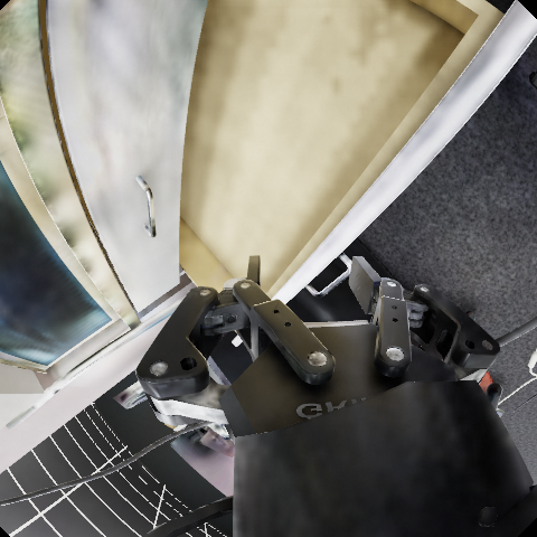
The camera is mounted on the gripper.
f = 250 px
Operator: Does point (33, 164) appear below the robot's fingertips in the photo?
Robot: No.
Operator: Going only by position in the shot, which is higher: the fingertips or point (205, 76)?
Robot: Point (205, 76).
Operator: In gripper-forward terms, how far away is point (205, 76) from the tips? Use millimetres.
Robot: ~304 mm.
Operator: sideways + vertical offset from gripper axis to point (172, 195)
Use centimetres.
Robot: 16.4 cm left, 1.3 cm up.
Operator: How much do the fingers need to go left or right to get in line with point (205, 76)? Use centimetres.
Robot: 12.3 cm left.
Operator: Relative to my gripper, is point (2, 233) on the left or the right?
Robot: Left.
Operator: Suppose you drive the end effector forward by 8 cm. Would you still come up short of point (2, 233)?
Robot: No.
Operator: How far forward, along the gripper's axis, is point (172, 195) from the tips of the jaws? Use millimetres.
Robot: ~226 mm.
